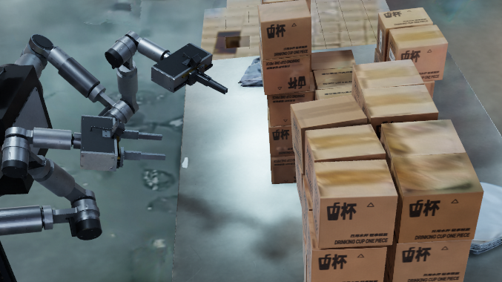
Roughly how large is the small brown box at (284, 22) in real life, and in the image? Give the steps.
Physical span ≈ 17.0 cm
Edge pixels: (282, 2), (288, 57)
Span in the image = √((288 - 282)² + (57 - 2)²) = 55 px
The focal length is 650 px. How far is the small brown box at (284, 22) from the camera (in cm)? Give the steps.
Depth = focal length · physical span / span in the image = 650 · 17.0 / 55 = 200.9 cm
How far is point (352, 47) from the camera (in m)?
3.062
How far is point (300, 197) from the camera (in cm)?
161.0
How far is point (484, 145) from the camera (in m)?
2.366
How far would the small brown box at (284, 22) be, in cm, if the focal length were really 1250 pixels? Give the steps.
Depth = focal length · physical span / span in the image = 1250 · 17.0 / 55 = 386.4 cm
